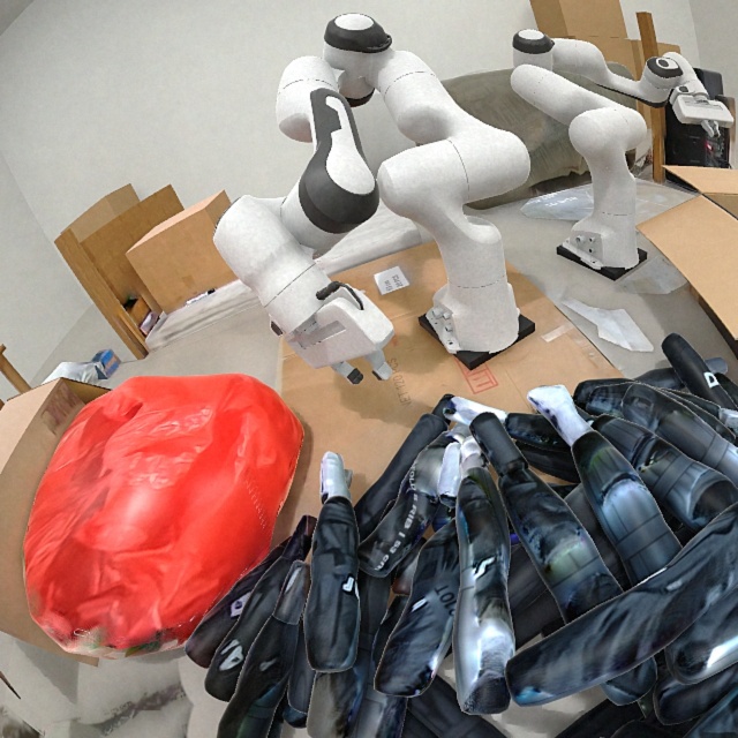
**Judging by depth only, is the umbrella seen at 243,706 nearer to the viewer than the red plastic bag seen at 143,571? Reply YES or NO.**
YES

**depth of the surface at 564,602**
The estimated depth of the surface at 564,602 from the camera is 222 mm.

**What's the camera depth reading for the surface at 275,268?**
Relative to the camera, the surface at 275,268 sits at a depth of 408 mm.

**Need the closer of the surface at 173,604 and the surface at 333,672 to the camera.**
The nearer to the camera, of the surface at 173,604 and the surface at 333,672, is the surface at 333,672.

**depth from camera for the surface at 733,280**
The distance between the lens and the surface at 733,280 is 338 mm.

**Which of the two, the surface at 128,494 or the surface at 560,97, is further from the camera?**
Out of the surface at 128,494 and the surface at 560,97, the one further from the camera is the surface at 560,97.

